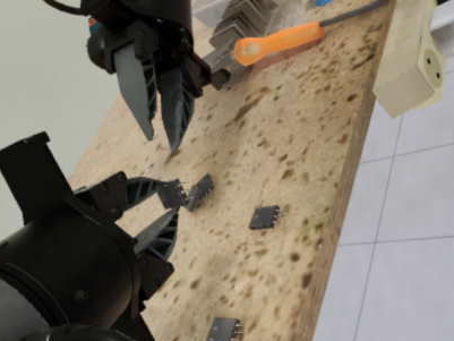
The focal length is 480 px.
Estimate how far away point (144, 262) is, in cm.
27.9
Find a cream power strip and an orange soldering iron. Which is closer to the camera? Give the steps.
Cream power strip: at (397, 75), depth ≈ 41.3 cm
Orange soldering iron: at (256, 47), depth ≈ 54.8 cm
Compare the depths: 41.3 < 54.8
Answer: cream power strip
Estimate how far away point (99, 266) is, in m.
0.226
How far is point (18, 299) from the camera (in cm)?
18.3
